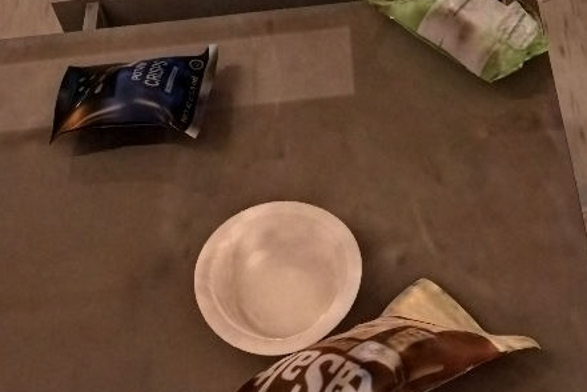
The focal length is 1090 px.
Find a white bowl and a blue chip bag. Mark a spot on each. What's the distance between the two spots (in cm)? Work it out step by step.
White bowl: at (244, 291), depth: about 101.7 cm
Blue chip bag: at (161, 79), depth: about 109.7 cm
Difference across the image: about 21.9 cm
Depth difference = 109.7 - 101.7 = 8.0 cm
Straight-line distance = sqrt(difference across the image^2 + depth difference^2) = sqrt(21.9^2 + 8.0^2) = 23.3 cm
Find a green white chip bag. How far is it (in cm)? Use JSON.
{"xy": [439, 0], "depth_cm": 113.7}
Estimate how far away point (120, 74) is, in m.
1.10
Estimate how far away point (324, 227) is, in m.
1.01
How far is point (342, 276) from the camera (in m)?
0.98
